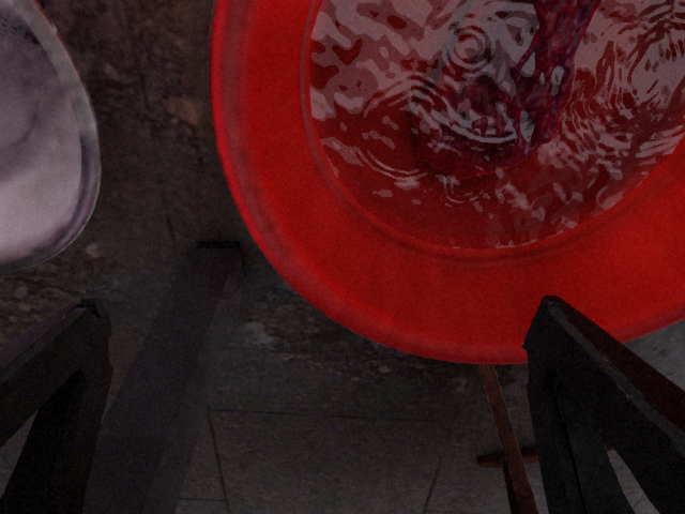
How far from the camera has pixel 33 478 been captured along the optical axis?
0.083m

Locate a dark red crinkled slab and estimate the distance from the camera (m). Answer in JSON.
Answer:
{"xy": [559, 19], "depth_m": 0.361}

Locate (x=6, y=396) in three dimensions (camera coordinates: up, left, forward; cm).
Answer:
(-2.1, 5.0, 6.9)

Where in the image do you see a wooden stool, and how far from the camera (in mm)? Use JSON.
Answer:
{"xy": [520, 504], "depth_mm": 567}

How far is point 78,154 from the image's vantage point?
1.501 ft

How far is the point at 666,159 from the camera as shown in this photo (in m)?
0.427

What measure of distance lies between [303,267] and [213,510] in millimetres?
817

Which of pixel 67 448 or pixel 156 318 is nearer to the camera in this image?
pixel 67 448

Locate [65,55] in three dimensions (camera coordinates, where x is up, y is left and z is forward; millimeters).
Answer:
(154, 211, 351)

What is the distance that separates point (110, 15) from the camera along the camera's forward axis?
0.413 metres

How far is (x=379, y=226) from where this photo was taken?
470 millimetres

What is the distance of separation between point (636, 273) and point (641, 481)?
0.425 m

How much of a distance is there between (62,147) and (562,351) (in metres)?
0.537

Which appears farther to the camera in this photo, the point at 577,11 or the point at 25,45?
the point at 25,45

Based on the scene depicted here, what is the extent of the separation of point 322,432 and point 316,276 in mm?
489

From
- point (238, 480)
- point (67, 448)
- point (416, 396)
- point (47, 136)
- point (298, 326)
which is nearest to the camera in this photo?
point (67, 448)

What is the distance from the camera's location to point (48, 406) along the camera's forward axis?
8.8cm

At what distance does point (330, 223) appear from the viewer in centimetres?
42.0

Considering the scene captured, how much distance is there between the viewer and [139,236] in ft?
1.819
